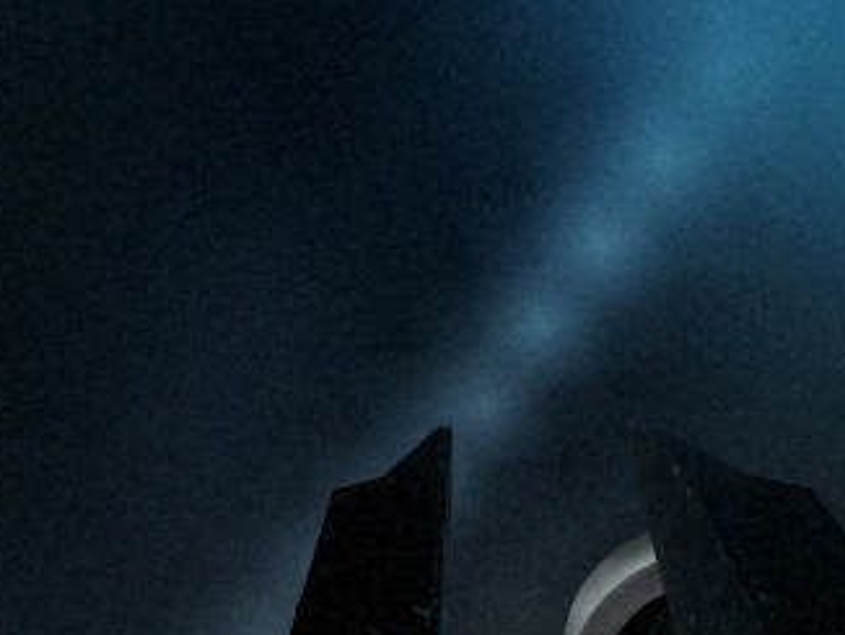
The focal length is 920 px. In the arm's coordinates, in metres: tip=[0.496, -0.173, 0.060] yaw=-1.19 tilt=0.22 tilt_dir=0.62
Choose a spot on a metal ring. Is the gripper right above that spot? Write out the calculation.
Metal ring: pixel (633, 566)
Spot straight below the gripper: (536, 389)
Gap right in the picture ≈ 0.016 m
Gap up in the picture ≈ -0.027 m
Picture right, in the arm's axes = (cos(yaw), sin(yaw)) = (cos(-1.19), sin(-1.19)) = (0.372, -0.928)
Picture up, in the arm's axes = (-sin(yaw), cos(yaw)) = (0.928, 0.372)
Move = gap right × picture right + gap up × picture up = 0.016 × (0.372, -0.928) + (-0.027) × (0.928, 0.372) = (-0.019, -0.025) m
Target = tip + move = (0.496, -0.173) + (-0.019, -0.025) = (0.477, -0.198) m
Length of the move = √((-0.019)² + (-0.025)²) = 0.031 m
Lined up (within 0.02 m)? 0.031 ≥ 0.02, so no
